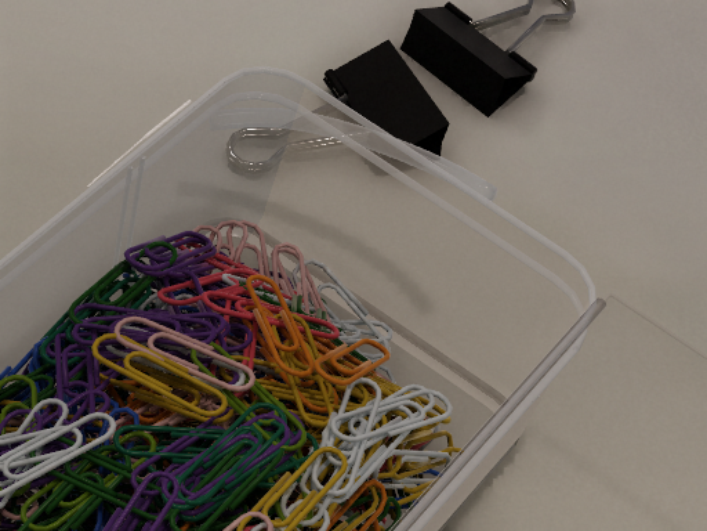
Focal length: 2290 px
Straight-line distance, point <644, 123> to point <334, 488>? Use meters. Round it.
About 0.16 metres
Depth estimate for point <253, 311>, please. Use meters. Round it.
About 0.45 metres
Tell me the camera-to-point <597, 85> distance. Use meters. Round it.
About 0.56 metres
